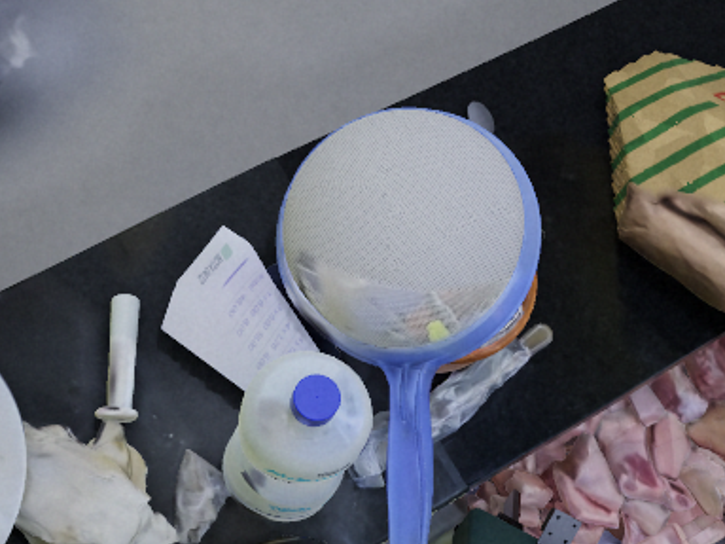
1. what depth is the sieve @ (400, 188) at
About 101.9 cm
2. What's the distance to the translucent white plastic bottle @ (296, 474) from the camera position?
About 90.6 cm
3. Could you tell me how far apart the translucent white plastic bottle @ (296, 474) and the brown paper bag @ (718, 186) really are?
About 49.4 cm
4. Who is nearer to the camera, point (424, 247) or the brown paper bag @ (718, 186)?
Point (424, 247)
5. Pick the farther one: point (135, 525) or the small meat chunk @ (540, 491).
The small meat chunk @ (540, 491)
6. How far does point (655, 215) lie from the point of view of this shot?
About 118.0 cm
